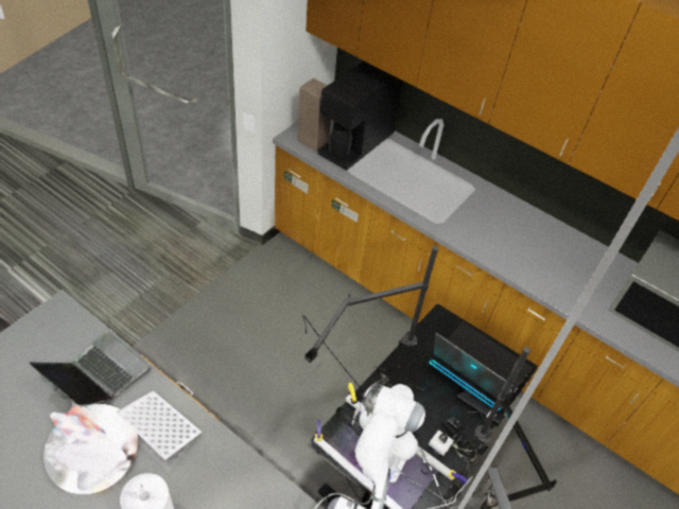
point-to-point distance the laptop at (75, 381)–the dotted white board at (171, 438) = 1.6 feet
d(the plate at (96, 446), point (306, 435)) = 4.6 feet
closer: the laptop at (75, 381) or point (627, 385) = The laptop at (75, 381)
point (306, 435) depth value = 12.6 feet
